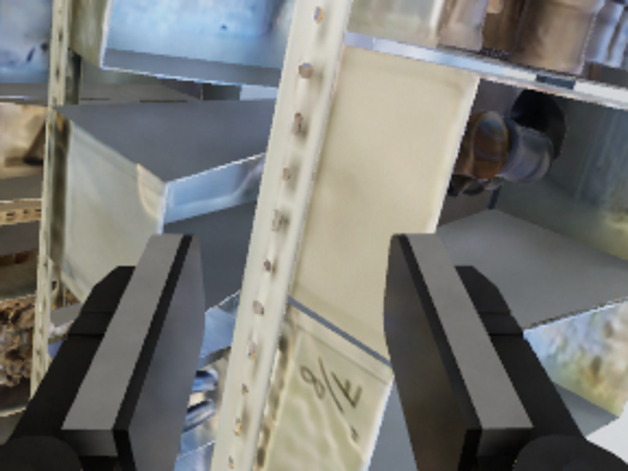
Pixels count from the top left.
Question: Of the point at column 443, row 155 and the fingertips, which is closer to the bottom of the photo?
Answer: The fingertips are nearer the bottom of the photo than the point at column 443, row 155.

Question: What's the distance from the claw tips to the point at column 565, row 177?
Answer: About 0.445 m from the point at column 565, row 177.

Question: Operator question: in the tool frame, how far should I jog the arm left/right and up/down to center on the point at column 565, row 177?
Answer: Go 0.243 m right and 0.155 m down.

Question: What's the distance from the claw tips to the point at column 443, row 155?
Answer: About 0.133 m from the point at column 443, row 155.

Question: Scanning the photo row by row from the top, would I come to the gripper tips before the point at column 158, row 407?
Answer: Yes.

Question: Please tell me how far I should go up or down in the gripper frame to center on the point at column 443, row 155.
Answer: It's 0.028 m down in the gripper's frame.

